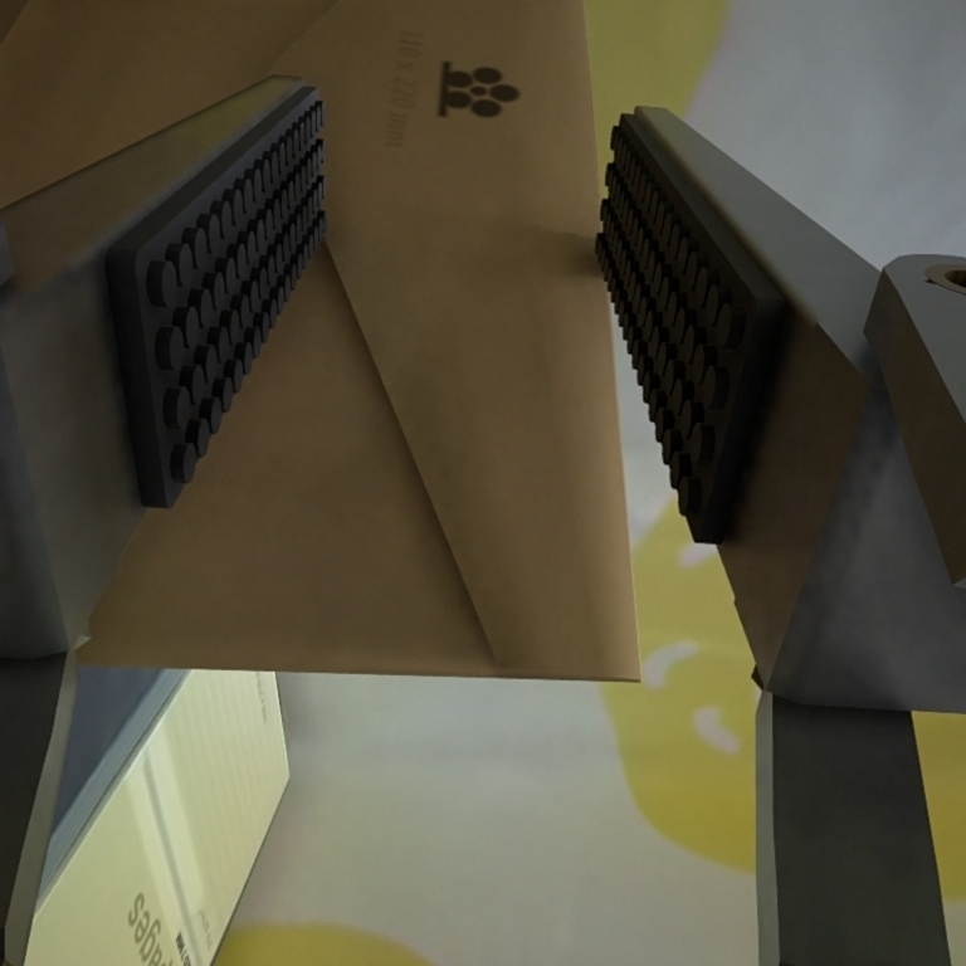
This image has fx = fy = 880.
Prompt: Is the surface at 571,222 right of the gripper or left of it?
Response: The surface at 571,222? right.

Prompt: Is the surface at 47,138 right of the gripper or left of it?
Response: The surface at 47,138? left.

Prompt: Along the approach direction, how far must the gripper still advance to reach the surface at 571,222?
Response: Approx. 0.6 cm.

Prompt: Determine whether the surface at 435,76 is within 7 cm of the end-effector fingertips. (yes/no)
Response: Yes.

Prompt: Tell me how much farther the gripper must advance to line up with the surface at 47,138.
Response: Still 2.3 cm.

